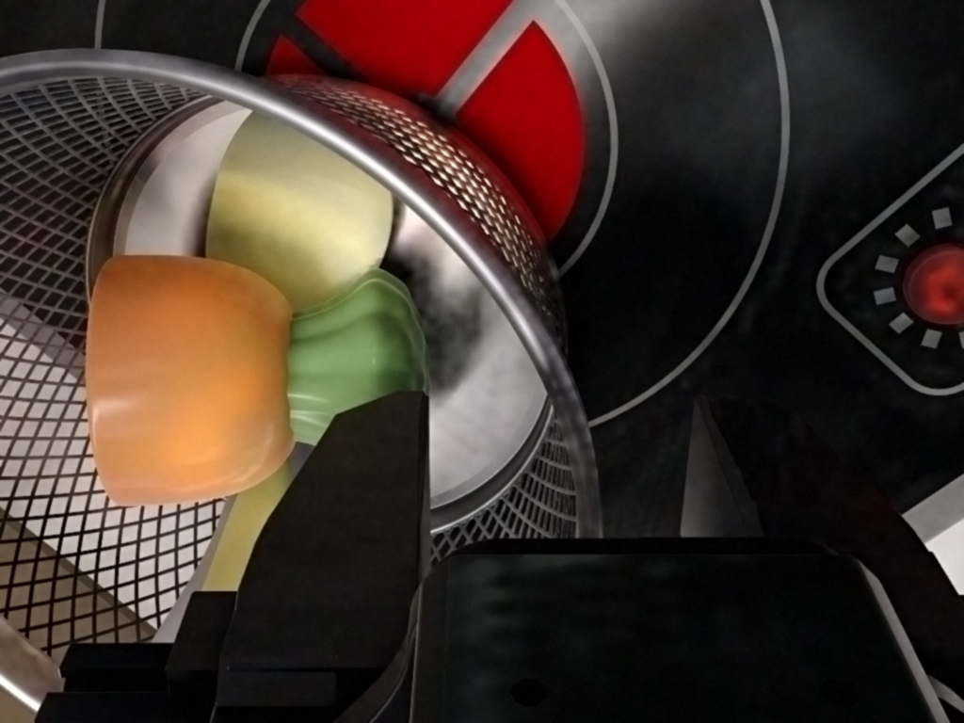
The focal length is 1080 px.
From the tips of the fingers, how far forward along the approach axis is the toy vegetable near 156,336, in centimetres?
1.2 centimeters.
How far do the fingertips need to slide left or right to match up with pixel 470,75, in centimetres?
1.2 centimeters to the left.
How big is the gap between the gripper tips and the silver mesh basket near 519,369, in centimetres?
3.8 centimeters.
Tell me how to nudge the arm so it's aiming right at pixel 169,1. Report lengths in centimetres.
5.7 centimeters to the left and 4.8 centimeters up.
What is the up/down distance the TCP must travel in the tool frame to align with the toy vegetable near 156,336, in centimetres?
1.3 centimeters up.
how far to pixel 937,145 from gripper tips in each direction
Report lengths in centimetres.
5.1 centimeters to the right, 3.4 centimeters up and 2.6 centimeters forward.
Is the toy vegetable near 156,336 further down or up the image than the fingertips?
Up.
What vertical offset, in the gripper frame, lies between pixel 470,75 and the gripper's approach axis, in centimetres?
4.0 centimeters up.
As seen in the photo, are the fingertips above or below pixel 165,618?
Above.
